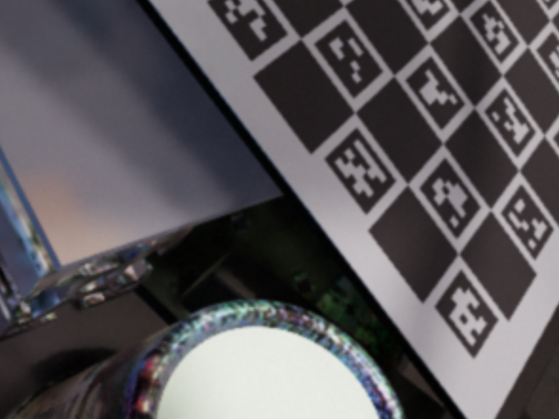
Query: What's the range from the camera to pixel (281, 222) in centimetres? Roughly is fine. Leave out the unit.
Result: 24
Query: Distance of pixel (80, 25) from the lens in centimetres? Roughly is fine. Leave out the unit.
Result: 18
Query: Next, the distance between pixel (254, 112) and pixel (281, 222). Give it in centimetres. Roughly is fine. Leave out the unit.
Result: 7
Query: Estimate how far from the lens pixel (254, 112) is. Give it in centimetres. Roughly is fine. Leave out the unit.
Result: 17
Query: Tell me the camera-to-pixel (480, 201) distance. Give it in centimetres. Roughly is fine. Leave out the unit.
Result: 21
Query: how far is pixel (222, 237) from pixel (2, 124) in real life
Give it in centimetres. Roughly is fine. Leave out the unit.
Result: 8
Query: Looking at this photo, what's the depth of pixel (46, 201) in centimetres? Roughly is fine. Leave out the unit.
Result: 16
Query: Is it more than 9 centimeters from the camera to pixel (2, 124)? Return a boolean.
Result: true
